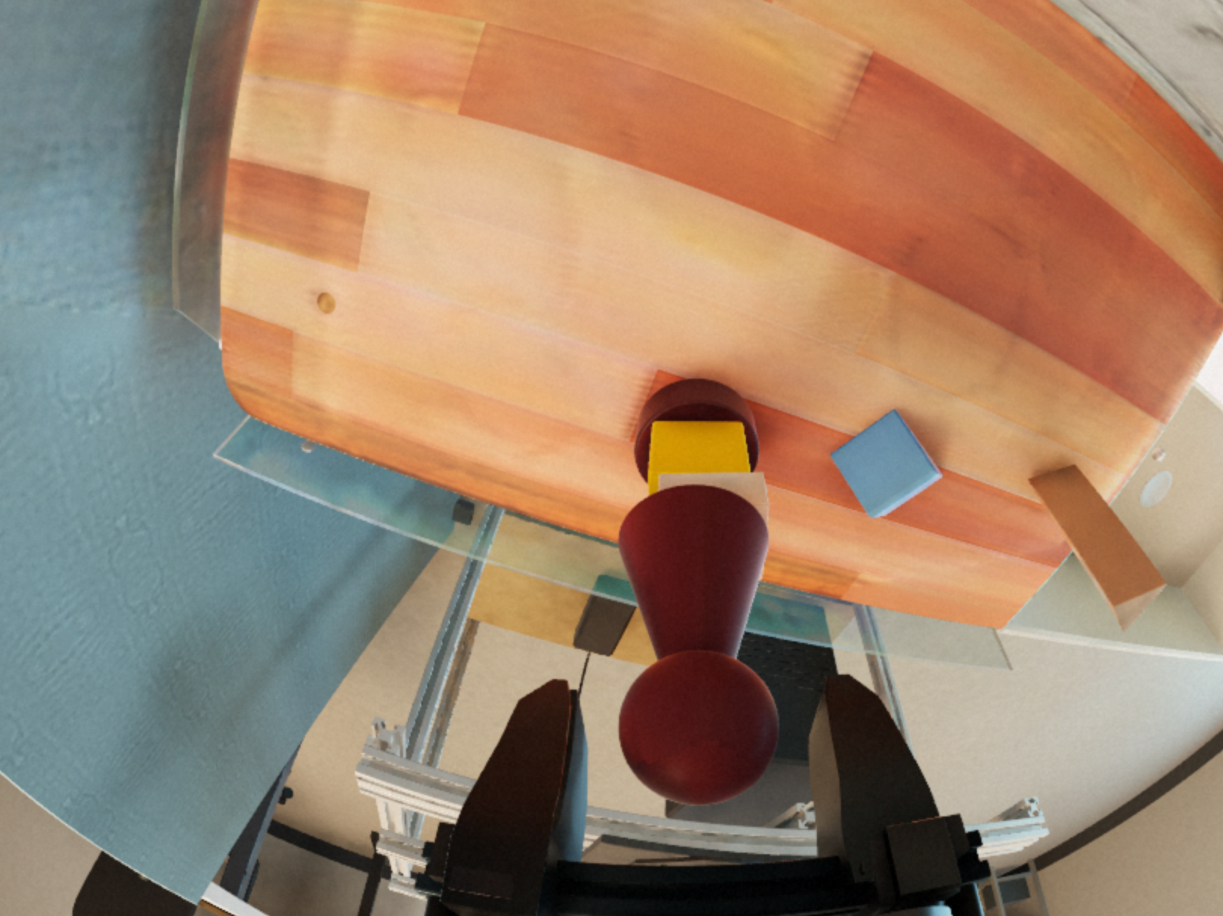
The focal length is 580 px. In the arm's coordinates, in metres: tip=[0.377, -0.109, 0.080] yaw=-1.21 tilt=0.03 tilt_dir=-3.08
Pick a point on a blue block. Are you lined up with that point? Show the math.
Blue block: at (874, 462)
Going straight down, the gripper lands at: (696, 556)
Gap right in the picture ≈ 0.065 m
Gap up in the picture ≈ -0.005 m (measured in the arm's xy plane; from this camera angle, the point appears above the landing spot)
Picture right, in the arm's axes = (cos(yaw), sin(yaw)) = (cos(-1.21), sin(-1.21)) = (0.353, -0.936)
Picture up, in the arm's axes = (-sin(yaw), cos(yaw)) = (0.936, 0.353)
Move = gap right × picture right + gap up × picture up = 0.065 × (0.353, -0.936) + (-0.005) × (0.936, 0.353) = (0.018, -0.063) m
New position = tip + move = (0.377, -0.109) + (0.018, -0.063) = (0.395, -0.172) m
Distance to move = √(0.018² + (-0.063)²) = 0.066 m
Lined up (within 0.02 m)? 0.066 ≥ 0.02, so no
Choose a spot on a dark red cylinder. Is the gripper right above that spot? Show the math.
Dark red cylinder: at (693, 400)
Going straight down, the gripper lands at: (696, 556)
Gap right in the picture ≈ 0.000 m
Gap up in the picture ≈ 0.022 m
Picture right, in the arm's axes = (cos(yaw), sin(yaw)) = (cos(-1.21), sin(-1.21)) = (0.353, -0.936)
Picture up, in the arm's axes = (-sin(yaw), cos(yaw)) = (0.936, 0.353)
Move = gap right × picture right + gap up × picture up = 0.000 × (0.353, -0.936) + 0.022 × (0.936, 0.353) = (0.021, 0.008) m
New position = tip + move = (0.377, -0.109) + (0.021, 0.008) = (0.398, -0.101) m
Distance to move = √(0.021² + 0.008²) = 0.022 m
Lined up (within 0.02 m)? 0.022 ≥ 0.02, so no
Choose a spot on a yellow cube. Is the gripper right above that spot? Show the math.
Yellow cube: at (698, 441)
Going straight down, the gripper lands at: (696, 556)
Gap right in the picture ≈ 0.001 m
Gap up in the picture ≈ 0.017 m
Picture right, in the arm's axes = (cos(yaw), sin(yaw)) = (cos(-1.21), sin(-1.21)) = (0.353, -0.936)
Picture up, in the arm's axes = (-sin(yaw), cos(yaw)) = (0.936, 0.353)
Move = gap right × picture right + gap up × picture up = 0.001 × (0.353, -0.936) + 0.017 × (0.936, 0.353) = (0.016, 0.005) m
New position = tip + move = (0.377, -0.109) + (0.016, 0.005) = (0.393, -0.104) m
Distance to move = √(0.016² + 0.005²) = 0.017 m
Lined up (within 0.02 m)? 0.017 < 0.02, so yes
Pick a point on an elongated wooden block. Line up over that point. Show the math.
Elongated wooden block: at (1098, 542)
Going straight down, the gripper lands at: (696, 556)
Gap right in the picture ≈ 0.151 m
Gap up in the picture ≈ -0.020 m (measured in the arm's xy plane; from this camera angle, the point appears above the landing spot)
Picture right, in the arm's axes = (cos(yaw), sin(yaw)) = (cos(-1.21), sin(-1.21)) = (0.353, -0.936)
Picture up, in the arm's axes = (-sin(yaw), cos(yaw)) = (0.936, 0.353)
Move = gap right × picture right + gap up × picture up = 0.151 × (0.353, -0.936) + (-0.020) × (0.936, 0.353) = (0.035, -0.148) m
New position = tip + move = (0.377, -0.109) + (0.035, -0.148) = (0.412, -0.257) m
Distance to move = √(0.035² + (-0.148)²) = 0.152 m
Already lined up (within 0.02 m)? 0.152 ≥ 0.02, so no
